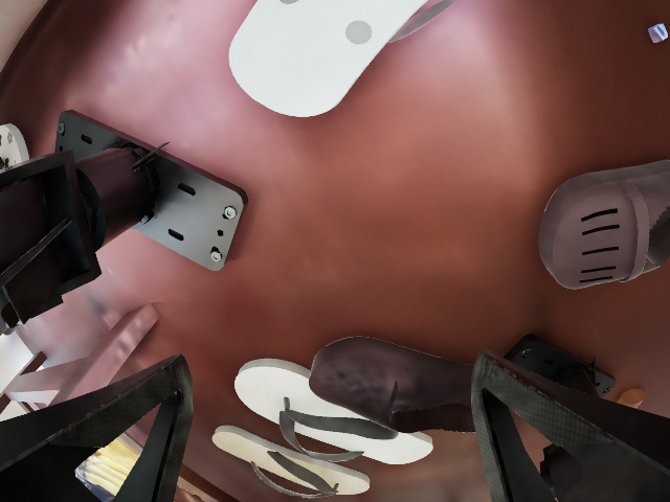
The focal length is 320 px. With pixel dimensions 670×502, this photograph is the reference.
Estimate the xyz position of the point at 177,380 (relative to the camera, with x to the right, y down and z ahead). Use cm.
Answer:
(-4.9, 4.0, 8.4)

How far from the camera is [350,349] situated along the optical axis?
0.796ft

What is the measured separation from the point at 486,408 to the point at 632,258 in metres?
0.175

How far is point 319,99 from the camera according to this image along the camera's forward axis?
155mm

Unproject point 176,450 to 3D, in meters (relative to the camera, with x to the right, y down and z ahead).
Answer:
(-0.048, 0.061, 0.075)

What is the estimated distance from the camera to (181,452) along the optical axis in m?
0.078

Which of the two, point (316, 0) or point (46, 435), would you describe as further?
point (316, 0)

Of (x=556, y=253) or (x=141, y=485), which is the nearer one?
(x=141, y=485)

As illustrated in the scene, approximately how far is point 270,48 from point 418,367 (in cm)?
25.2

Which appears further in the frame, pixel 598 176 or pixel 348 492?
pixel 348 492

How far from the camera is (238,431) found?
1.186ft

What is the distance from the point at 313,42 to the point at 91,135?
0.628ft

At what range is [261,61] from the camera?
148 millimetres

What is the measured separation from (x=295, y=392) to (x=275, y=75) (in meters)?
0.277

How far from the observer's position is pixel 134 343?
24.4cm

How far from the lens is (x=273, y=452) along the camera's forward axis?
0.365 m

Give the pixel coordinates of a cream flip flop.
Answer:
(232, 438)

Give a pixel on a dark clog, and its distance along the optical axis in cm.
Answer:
(350, 371), 23.6 cm

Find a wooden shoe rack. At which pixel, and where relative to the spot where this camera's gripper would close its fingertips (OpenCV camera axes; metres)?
[38, 395], offset (-0.333, 0.124, 0.124)

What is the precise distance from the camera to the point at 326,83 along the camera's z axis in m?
0.151
